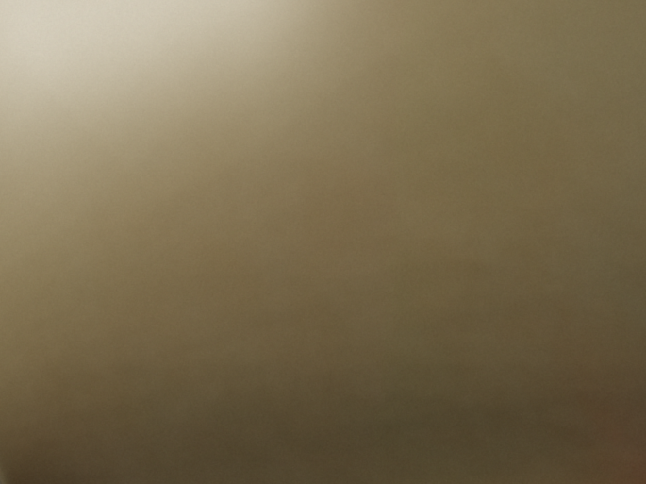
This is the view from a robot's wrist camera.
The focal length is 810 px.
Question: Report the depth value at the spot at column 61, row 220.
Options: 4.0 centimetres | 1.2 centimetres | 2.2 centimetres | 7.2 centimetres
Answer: 7.2 centimetres

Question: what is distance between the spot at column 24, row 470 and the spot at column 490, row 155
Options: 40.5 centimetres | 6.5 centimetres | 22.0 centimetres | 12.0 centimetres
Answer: 6.5 centimetres

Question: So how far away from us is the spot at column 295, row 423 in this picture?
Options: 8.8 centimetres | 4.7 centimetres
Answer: 8.8 centimetres

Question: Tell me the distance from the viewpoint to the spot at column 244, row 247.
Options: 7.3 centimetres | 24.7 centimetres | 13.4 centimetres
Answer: 7.3 centimetres

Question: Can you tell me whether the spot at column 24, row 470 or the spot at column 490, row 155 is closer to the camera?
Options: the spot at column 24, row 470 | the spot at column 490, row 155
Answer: the spot at column 490, row 155

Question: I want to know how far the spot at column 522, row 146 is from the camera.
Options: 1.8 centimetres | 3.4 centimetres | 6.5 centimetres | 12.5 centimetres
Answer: 6.5 centimetres

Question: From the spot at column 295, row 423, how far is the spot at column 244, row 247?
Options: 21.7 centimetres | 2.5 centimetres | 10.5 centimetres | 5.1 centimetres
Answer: 2.5 centimetres

